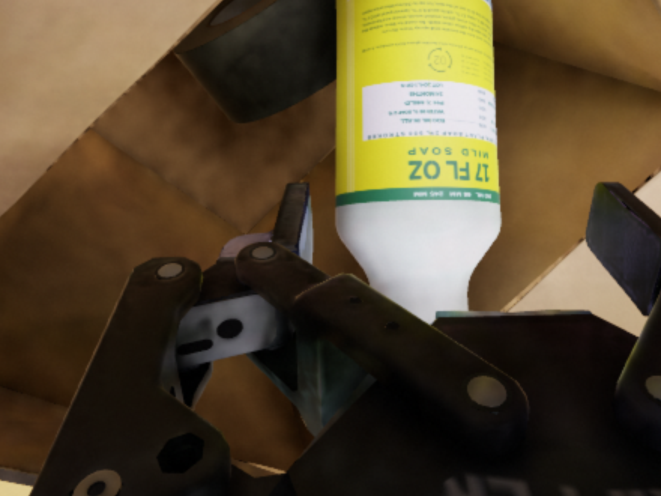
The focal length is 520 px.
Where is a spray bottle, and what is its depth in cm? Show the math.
Pixel: (433, 143)
Opposite edges: (336, 119), (495, 118)
Size in pixels = √((495 − 336)² + (119 − 118)²) = 159 px
Real size ≈ 6.3 cm
Depth = focal length × real size / size in pixels = 520 × 6.3 / 159 = 20.6 cm
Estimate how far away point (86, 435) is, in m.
0.071
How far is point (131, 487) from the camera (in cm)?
6.4
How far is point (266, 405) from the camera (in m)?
0.252
